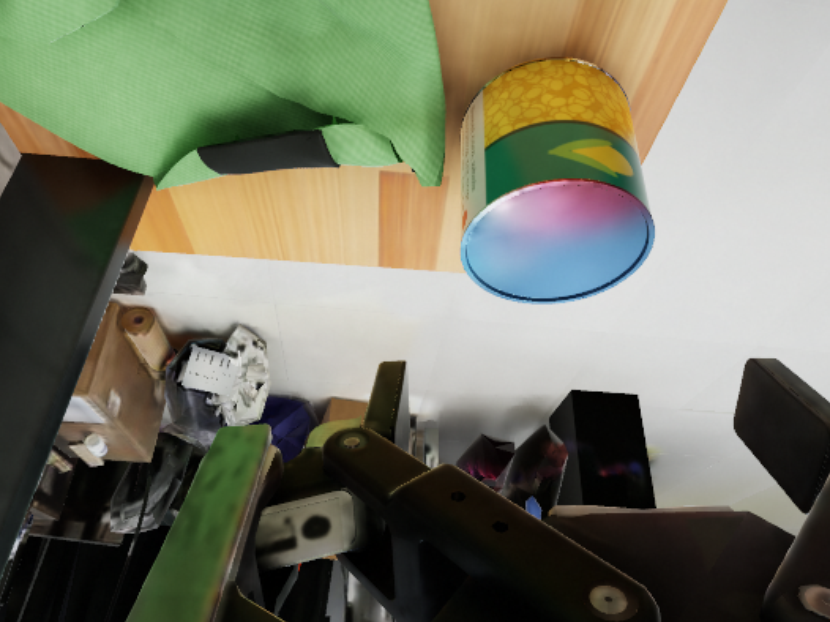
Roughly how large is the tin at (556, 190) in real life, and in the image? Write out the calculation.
True size ≈ 8.4 cm
Edges: (555, 57), (558, 302)
Apparent size = √((558 - 555)² + (302 - 57)²) = 245 px
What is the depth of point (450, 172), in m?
0.25
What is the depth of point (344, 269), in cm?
124.6
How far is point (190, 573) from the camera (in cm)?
7.7
